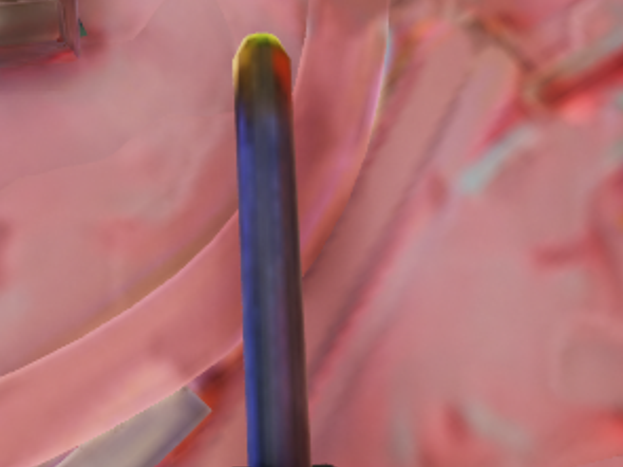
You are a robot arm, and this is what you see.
**Let me know the depth of the spot at 427,432. Answer in cm. Leave out the unit.**
13.4

**How much is the distance from the spot at 235,387 to the spot at 402,411? Answer in cm. Leave out the unit.**
2.6

**Does the spot at 235,387 lie beyond 7 cm of the camera? True or false?**
True

**Depth estimate for the spot at 495,214, please. Answer in cm. Leave out the unit.**
14.2

**For this image, determine the depth of the spot at 619,372. Answer in cm. Leave out the unit.**
13.7

**Is the spot at 47,87 less than 20 cm away from where the picture was taken? True or false?**
True

**How far does the spot at 495,214 sit from the spot at 47,87? Answer in cm. Leave out the unit.**
7.7

**Can you tell how far the spot at 402,411 is from the camera? Answer in cm. Leave out the unit.**
13.5

